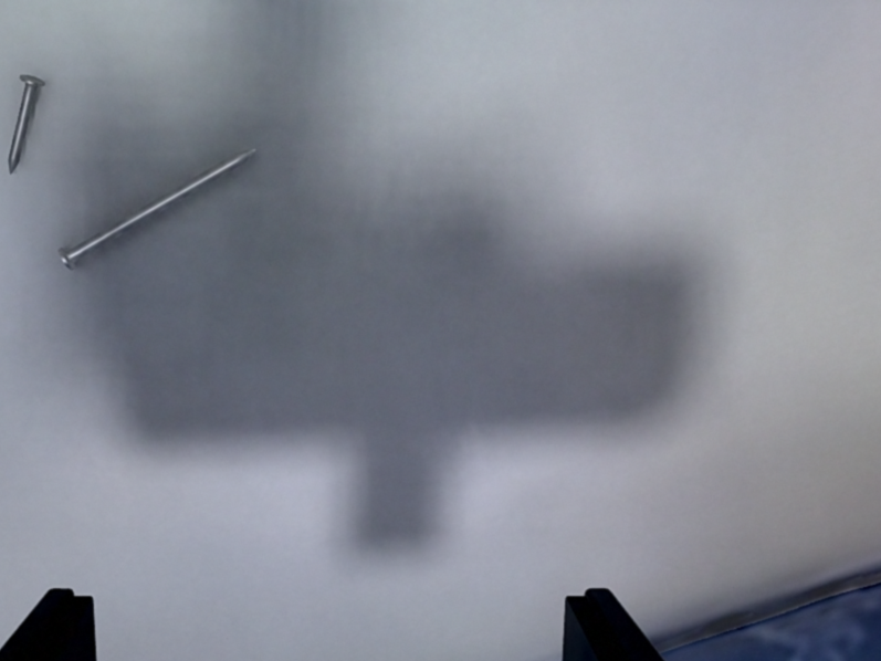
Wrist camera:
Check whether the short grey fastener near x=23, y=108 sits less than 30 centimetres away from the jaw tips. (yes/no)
Yes.
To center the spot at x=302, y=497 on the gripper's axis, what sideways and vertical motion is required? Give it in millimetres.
Left by 9 millimetres; down by 23 millimetres.
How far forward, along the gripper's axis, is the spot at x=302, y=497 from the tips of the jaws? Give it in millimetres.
139 millimetres.
